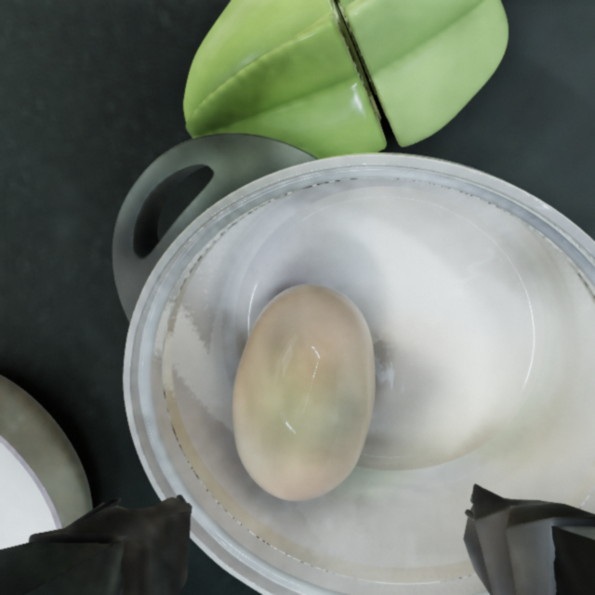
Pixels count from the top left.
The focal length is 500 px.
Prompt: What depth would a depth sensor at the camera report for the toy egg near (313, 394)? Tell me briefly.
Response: About 12.6 centimeters.

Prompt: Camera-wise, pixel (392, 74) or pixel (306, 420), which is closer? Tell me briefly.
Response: Pixel (392, 74) is in front.

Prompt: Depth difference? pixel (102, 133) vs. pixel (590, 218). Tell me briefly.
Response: Roughly 2.3 centimeters.

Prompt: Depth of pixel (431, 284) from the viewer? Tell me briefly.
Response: It's about 15.0 centimeters away.

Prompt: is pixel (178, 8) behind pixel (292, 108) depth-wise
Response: Yes

